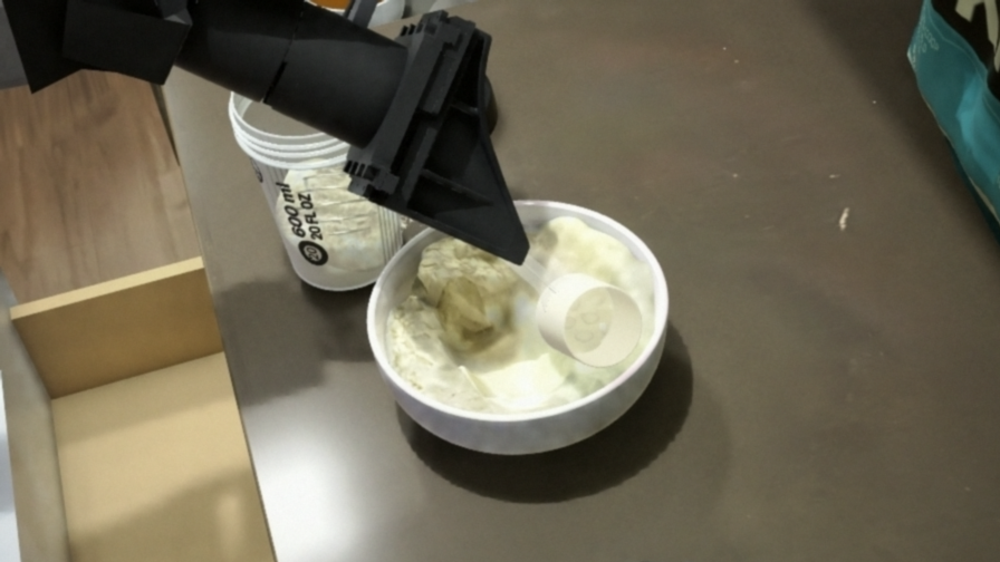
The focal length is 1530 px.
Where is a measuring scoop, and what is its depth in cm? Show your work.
Location: (590, 309)
Edge pixels: (549, 346), (580, 273)
Apparent size = √((580 - 549)² + (346 - 273)²) = 79 px
Actual size ≈ 4.3 cm
Depth = focal length × actual size / apparent size = 1530 × 4.3 / 79 = 83.3 cm
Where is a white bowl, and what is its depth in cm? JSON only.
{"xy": [637, 376], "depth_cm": 80.0}
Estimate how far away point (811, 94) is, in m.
1.04
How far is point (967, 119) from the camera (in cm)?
92.8
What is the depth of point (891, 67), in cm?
105.6
